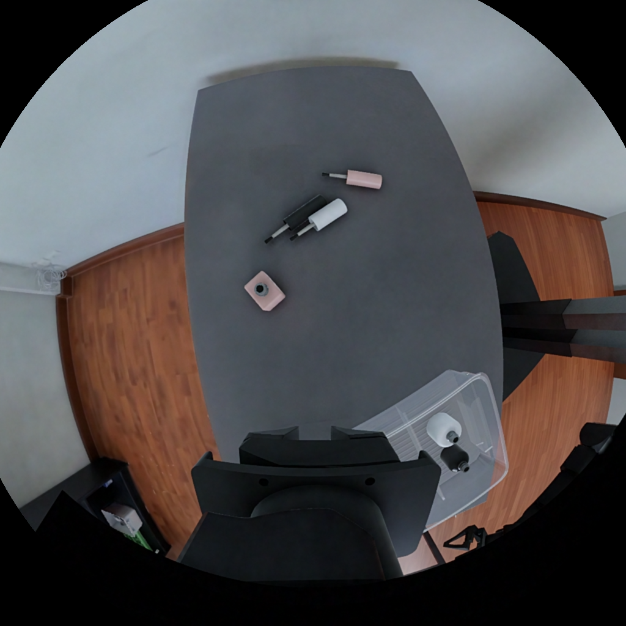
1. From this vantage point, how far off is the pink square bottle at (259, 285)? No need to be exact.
22 cm.
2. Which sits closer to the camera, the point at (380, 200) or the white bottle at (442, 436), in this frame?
The white bottle at (442, 436).
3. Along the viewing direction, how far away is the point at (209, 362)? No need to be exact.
27 cm.
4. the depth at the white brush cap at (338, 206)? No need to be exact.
25 cm.
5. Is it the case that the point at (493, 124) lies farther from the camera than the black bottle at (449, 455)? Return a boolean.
True
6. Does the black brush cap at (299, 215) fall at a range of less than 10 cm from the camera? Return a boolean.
False
